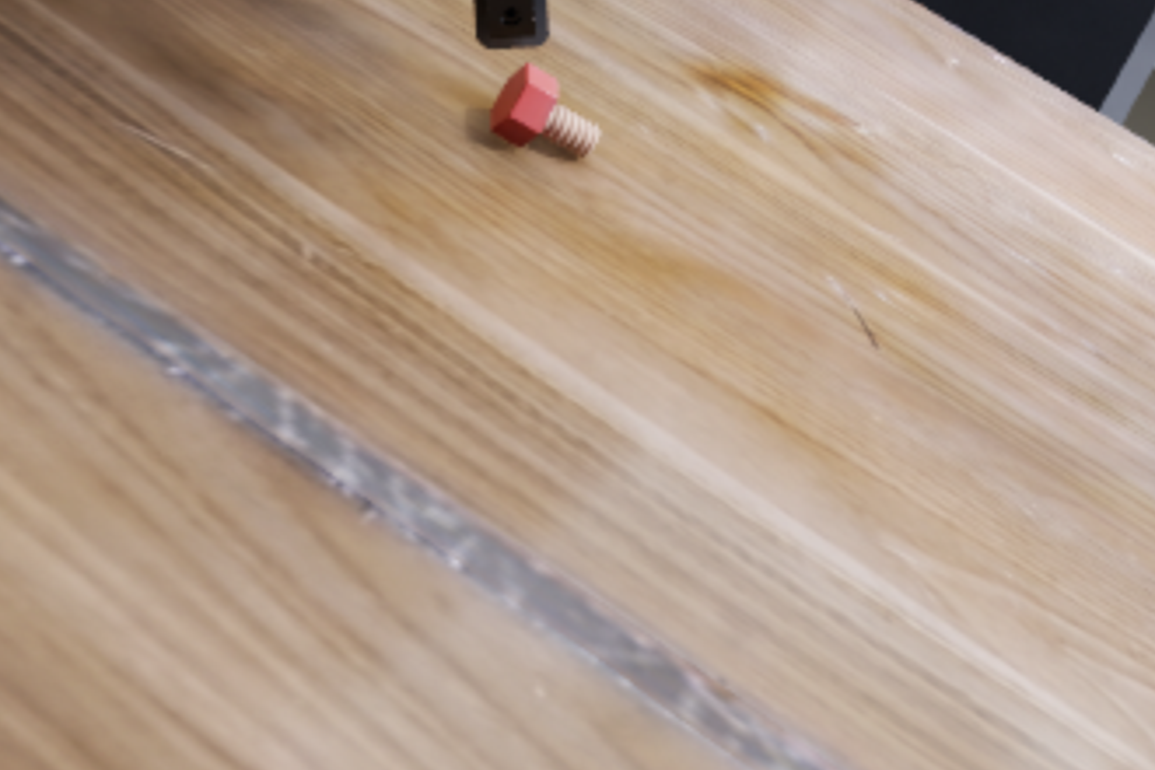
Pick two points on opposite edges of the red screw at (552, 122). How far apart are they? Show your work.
Real span ≈ 3.5 cm
Edge pixels: (500, 91), (592, 146)
Span in pixels = √((592 − 500)² + (146 − 91)²) = 107 px
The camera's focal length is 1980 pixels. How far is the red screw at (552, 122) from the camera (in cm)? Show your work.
Distance = focal length × real span ÷ span in pixels = 1980 × 3.5 ÷ 107 = 64.8 cm
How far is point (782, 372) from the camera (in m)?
0.609
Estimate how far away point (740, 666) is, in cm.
49.2
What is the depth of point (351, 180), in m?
0.601
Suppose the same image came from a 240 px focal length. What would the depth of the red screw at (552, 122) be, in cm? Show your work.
Distance = focal length × real span ÷ span in pixels = 240 × 3.5 ÷ 107 = 7.9 cm
